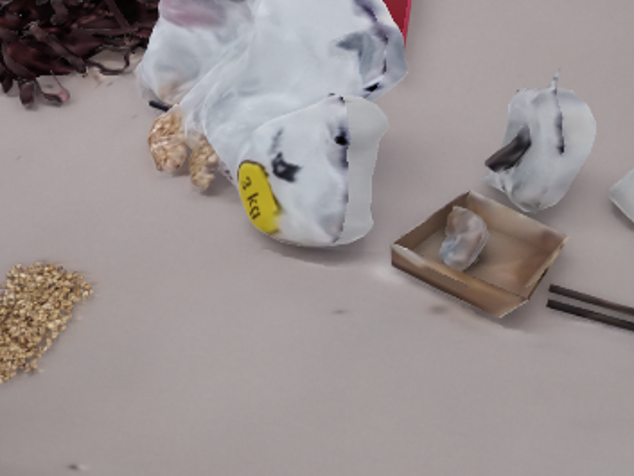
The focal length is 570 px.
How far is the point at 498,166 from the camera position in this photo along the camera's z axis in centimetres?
76.6

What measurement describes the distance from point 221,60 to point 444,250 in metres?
0.472

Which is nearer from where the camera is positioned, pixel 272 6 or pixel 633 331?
pixel 633 331

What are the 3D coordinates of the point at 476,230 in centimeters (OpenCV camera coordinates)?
(20.2, -0.9, 71.6)

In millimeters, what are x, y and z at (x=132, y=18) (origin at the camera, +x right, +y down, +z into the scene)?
(-365, -432, 1114)

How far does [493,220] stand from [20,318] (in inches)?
23.72

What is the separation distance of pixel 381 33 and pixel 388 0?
456 millimetres

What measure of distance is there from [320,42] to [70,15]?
0.610 metres

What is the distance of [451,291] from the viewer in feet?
2.292

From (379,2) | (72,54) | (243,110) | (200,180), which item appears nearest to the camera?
(379,2)

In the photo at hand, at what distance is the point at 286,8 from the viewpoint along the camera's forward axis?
74.2 centimetres

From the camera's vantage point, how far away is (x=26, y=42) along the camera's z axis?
1.032 metres

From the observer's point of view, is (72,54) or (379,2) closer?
(379,2)

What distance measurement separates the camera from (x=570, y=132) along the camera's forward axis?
0.703 m

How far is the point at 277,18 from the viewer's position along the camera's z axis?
0.751 meters

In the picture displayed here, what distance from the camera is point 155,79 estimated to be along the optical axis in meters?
0.943

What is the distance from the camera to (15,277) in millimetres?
743

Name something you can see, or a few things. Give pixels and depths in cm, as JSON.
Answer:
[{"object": "small cardboard tray", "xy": [516, 252], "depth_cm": 74.6}, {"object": "crumpled white bag", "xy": [543, 173], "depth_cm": 73.3}, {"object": "large white plastic bag", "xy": [223, 42], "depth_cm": 92.3}]
